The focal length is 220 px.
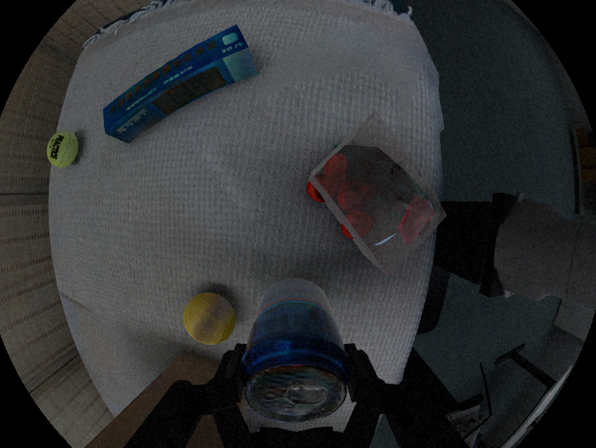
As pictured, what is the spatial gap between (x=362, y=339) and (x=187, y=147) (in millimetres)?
345

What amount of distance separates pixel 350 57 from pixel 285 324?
1.047ft

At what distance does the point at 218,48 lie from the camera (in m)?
0.172

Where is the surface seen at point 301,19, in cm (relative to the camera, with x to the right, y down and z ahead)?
(0.7, -30.8, 22.1)

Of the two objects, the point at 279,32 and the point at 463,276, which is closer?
the point at 279,32

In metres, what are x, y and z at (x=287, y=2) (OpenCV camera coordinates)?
(-0.015, -0.356, 0.217)

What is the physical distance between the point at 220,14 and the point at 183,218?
335mm

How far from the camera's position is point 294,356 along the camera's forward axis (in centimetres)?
9.1

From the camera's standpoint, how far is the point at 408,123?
24.0cm

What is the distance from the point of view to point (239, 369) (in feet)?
0.333

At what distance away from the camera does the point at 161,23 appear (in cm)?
21.0

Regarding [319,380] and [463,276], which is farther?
[463,276]

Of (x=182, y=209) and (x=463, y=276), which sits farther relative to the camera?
(x=463, y=276)

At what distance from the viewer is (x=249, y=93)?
0.760ft

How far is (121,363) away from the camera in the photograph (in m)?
0.263

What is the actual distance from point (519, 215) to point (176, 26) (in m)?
0.634

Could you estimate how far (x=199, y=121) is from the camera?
233mm
